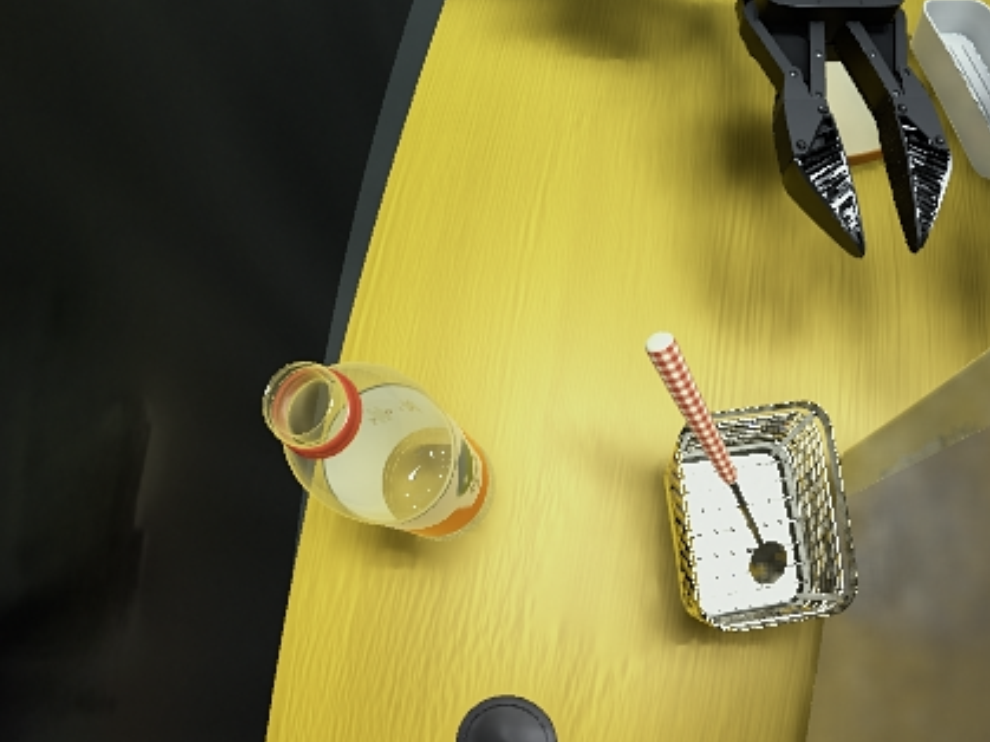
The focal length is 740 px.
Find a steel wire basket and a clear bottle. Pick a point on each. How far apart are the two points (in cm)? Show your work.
Steel wire basket: at (710, 587), depth: about 40.3 cm
Clear bottle: at (334, 426), depth: about 22.7 cm
Gap in the image plane: about 18.9 cm
Depth gap = 40.3 - 22.7 = 17.6 cm
Total distance = sqrt(gap in the image plane^2 + depth gap^2) = sqrt(18.9^2 + 17.6^2) = 25.8 cm
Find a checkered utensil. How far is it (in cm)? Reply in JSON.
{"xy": [707, 433], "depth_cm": 32.3}
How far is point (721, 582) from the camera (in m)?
0.403
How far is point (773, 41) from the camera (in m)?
0.335
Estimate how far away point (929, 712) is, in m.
0.225
